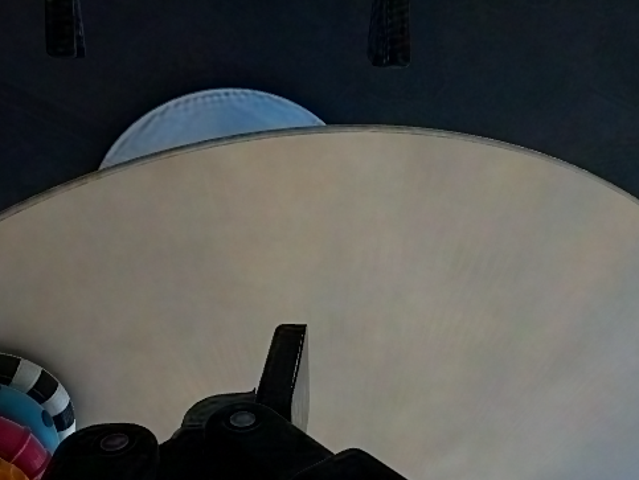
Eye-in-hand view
<question>If you stretched a string from the spot at (x=584, y=414) straight to the spot at (x=233, y=286), how long would it be? Report lengths in centimeters.</question>
<answer>Roughly 31.9 cm.</answer>
<question>How far from the camera would you say the spot at (x=517, y=410) is? Report lengths in centimeters.</question>
<answer>55.9 cm from the camera.</answer>
<question>Which of these is closer to the viewer: the spot at (x=398, y=278) or the spot at (x=584, y=414)?</question>
<answer>The spot at (x=398, y=278).</answer>
<question>depth from camera for the spot at (x=562, y=478)
Report lengths in centimeters.</question>
<answer>The depth is 59.8 cm.</answer>
<question>Tell me how far into the scene the spot at (x=233, y=286) sits, measured from the camera. Report lengths in centimeters.</question>
<answer>I'd say 46.8 cm.</answer>
